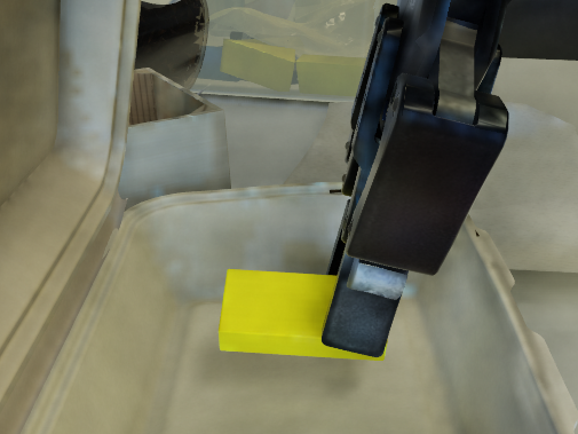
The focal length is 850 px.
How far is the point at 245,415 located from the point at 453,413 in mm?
73

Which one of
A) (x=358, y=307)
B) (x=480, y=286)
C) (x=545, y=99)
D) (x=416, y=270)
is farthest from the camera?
(x=545, y=99)

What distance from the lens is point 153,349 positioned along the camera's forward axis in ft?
1.113

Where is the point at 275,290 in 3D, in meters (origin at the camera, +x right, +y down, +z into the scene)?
(-0.005, 0.026, 0.297)

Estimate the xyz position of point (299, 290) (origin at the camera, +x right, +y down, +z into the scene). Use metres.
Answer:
(0.004, 0.026, 0.297)

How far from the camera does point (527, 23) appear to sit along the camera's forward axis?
4.328 ft

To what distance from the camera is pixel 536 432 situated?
233mm

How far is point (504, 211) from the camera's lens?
1.503 feet

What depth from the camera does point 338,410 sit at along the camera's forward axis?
0.299 meters

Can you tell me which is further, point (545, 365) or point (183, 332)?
point (183, 332)

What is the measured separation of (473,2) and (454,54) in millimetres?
14

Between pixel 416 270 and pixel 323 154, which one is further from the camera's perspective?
pixel 323 154

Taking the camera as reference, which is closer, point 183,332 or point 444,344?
point 444,344

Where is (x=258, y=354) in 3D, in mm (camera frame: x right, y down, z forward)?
(-12, 55, 337)

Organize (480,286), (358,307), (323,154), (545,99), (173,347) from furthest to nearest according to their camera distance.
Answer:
(545,99)
(323,154)
(173,347)
(480,286)
(358,307)

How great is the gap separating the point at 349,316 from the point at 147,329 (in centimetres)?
10.3

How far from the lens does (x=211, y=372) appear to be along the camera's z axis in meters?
0.327

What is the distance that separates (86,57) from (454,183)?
200mm

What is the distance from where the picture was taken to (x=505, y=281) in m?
0.300

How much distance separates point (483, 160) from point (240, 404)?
0.145 meters

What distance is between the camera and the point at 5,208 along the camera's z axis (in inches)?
11.89

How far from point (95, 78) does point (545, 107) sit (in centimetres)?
39.5

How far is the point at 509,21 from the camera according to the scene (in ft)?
4.360
